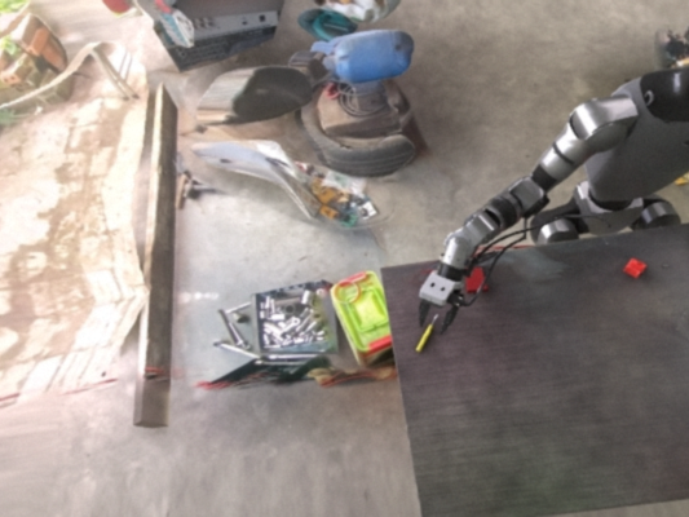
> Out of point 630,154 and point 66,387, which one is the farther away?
point 66,387
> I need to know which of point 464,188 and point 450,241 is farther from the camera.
point 464,188
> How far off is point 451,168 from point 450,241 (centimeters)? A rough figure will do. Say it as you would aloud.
one hundred thirty-three centimetres
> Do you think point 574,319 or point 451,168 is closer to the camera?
point 574,319
